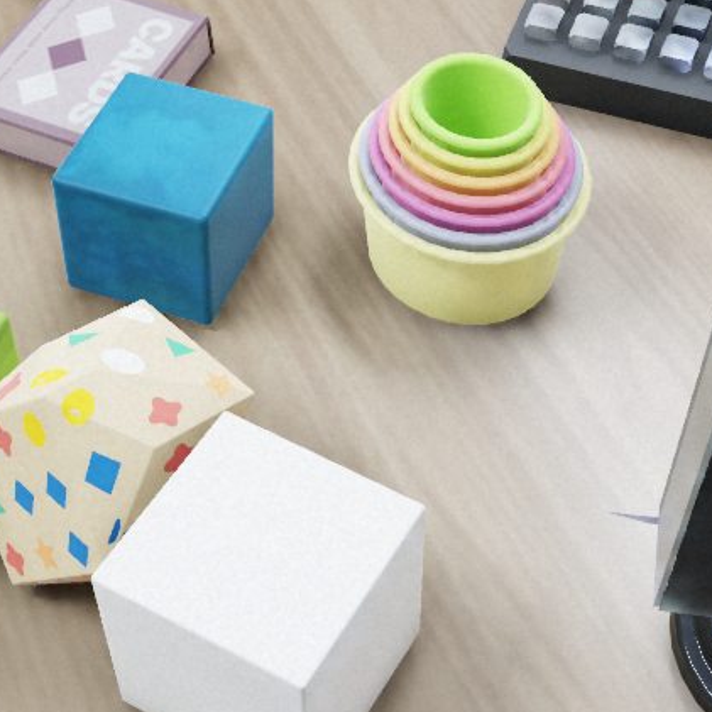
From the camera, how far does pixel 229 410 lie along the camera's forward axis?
0.44 meters

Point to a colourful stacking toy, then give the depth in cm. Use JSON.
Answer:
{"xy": [459, 274], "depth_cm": 50.1}

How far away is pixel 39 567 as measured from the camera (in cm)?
44.4

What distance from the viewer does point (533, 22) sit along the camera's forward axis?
0.58m

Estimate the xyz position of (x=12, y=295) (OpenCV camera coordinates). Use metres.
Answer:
(-0.117, -0.020, 0.540)

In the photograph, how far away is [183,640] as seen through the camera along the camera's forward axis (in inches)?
15.28

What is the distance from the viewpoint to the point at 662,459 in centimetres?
48.7

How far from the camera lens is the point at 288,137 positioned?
58.5cm

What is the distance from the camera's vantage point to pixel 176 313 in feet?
1.73

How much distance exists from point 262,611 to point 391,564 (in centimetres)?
3.6

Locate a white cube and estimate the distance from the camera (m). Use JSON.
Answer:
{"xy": [222, 579], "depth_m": 0.391}

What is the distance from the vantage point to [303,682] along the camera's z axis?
37.2 cm

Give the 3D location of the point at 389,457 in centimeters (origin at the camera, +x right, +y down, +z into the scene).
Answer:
(1.1, 3.3, 49.1)
